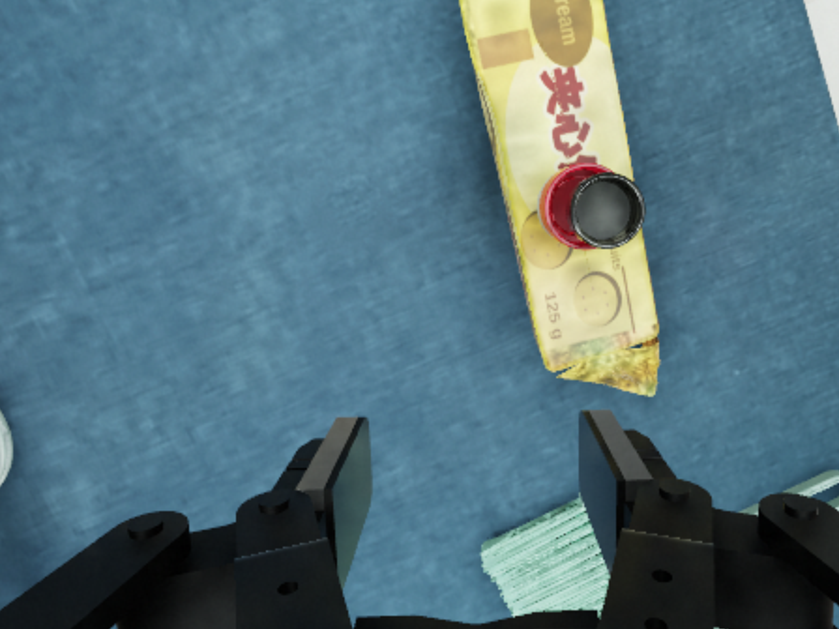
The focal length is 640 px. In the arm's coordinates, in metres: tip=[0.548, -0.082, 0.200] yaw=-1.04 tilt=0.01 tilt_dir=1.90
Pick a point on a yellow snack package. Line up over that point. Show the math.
Yellow snack package: pixel (544, 122)
Where the gripper would land: (474, 304)
Offset right in the picture ≈ 0.030 m
Offset up in the picture ≈ 0.084 m
Picture right, in the arm's axes = (cos(yaw), sin(yaw)) = (cos(-1.04), sin(-1.04)) = (0.506, -0.862)
Picture up, in the arm's axes = (-sin(yaw), cos(yaw)) = (0.862, 0.506)
Move = offset right · picture right + offset up · picture up = 0.030 · (0.506, -0.862) + 0.084 · (0.862, 0.506) = (0.088, 0.017) m
Goal = tip + move = (0.548, -0.082) + (0.088, 0.017) = (0.636, -0.065) m
Distance to move = √(0.088² + 0.017²) = 0.090 m
Lined up to begin with (within 0.02 m)? 0.090 ≥ 0.02, so no
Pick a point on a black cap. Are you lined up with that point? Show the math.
Black cap: pixel (600, 212)
Where the gripper would land: (474, 304)
Offset right in the picture ≈ 0.049 m
Offset up in the picture ≈ 0.049 m
Picture right, in the arm's axes = (cos(yaw), sin(yaw)) = (cos(-1.04), sin(-1.04)) = (0.506, -0.862)
Picture up, in the arm's axes = (-sin(yaw), cos(yaw)) = (0.862, 0.506)
Move = offset right · picture right + offset up · picture up = 0.049 · (0.506, -0.862) + 0.049 · (0.862, 0.506) = (0.067, -0.017) m
Goal = tip + move = (0.548, -0.082) + (0.067, -0.017) = (0.615, -0.099) m
Distance to move = √(0.067² + (-0.017)²) = 0.069 m
Lined up (within 0.02 m)? 0.069 ≥ 0.02, so no
